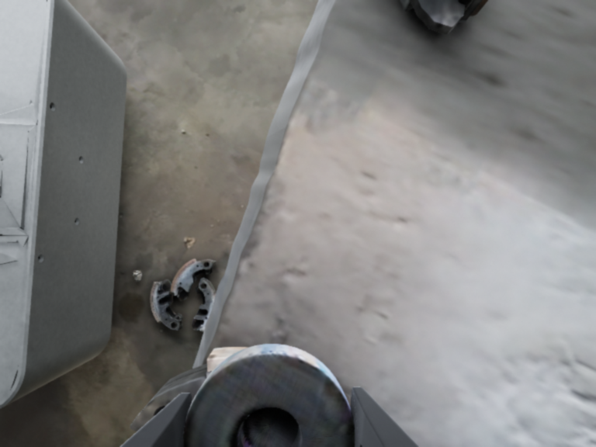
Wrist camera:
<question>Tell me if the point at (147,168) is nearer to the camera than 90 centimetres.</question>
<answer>Yes.</answer>
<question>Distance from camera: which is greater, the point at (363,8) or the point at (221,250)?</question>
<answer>My answer is the point at (221,250).</answer>
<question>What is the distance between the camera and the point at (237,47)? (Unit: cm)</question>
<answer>Somewhere near 66.8 centimetres.</answer>
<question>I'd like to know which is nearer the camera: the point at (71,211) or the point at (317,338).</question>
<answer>That's the point at (317,338).</answer>
